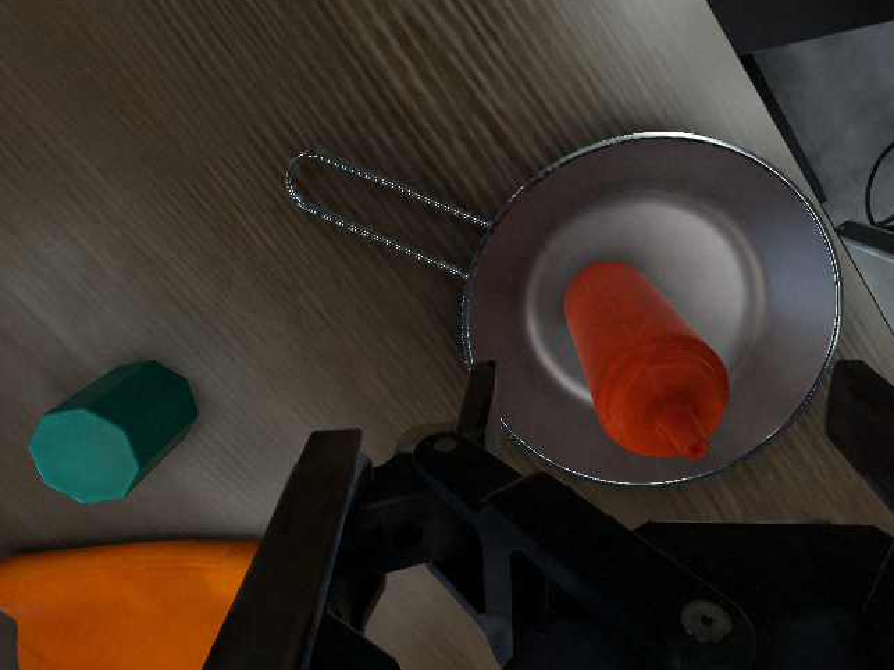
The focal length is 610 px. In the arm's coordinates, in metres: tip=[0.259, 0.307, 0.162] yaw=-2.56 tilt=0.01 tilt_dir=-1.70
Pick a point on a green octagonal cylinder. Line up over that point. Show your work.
Green octagonal cylinder: at (141, 431)
Where the gripper would land: (622, 294)
Error right in the picture ≈ -0.178 m
Error up in the picture ≈ -0.041 m
Picture right, in the arm's axes = (cos(yaw), sin(yaw)) = (cos(-2.56), sin(-2.56)) = (-0.836, -0.549)
Picture up, in the arm's axes = (-sin(yaw), cos(yaw)) = (0.549, -0.836)
Move = error right * picture right + error up * picture up = -0.178 * (-0.836, -0.549) + (-0.041) * (0.549, -0.836) = (0.126, 0.132) m
Target = tip + move = (0.259, 0.307) + (0.126, 0.132) = (0.385, 0.439) m
Length of the move = sqrt(0.126^2 + 0.132^2) = 0.182 m
Lined up already (within 0.02 m)? 0.182 >= 0.02, so no
